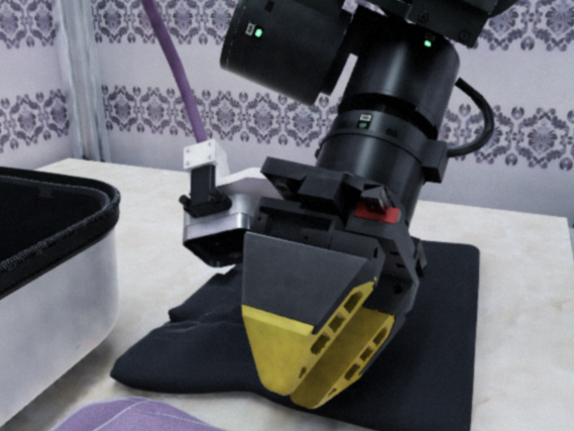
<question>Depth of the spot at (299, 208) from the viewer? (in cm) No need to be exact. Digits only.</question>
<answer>26</answer>
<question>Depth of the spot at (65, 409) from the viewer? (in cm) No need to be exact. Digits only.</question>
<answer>32</answer>
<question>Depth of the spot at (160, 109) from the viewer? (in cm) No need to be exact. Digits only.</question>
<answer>84</answer>
